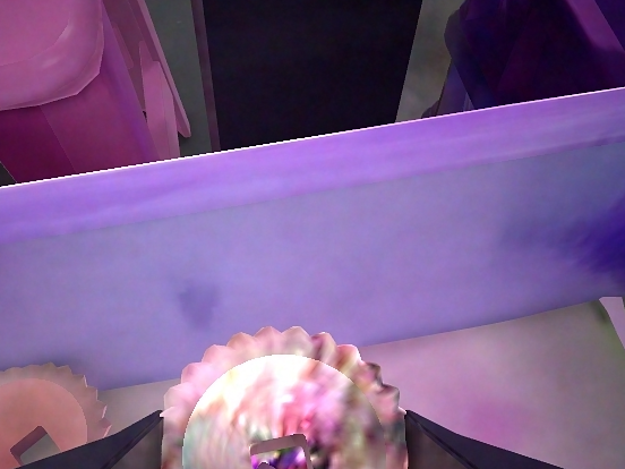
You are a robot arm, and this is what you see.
(1) Report the depth value at the crate near (616, 312).
Solution: 31.7 cm
(2) How far from the camera would you say pixel (513, 130) is?
Solution: 23.2 cm
(3) What's the camera depth reading for pixel (479, 67)?
Solution: 51.0 cm
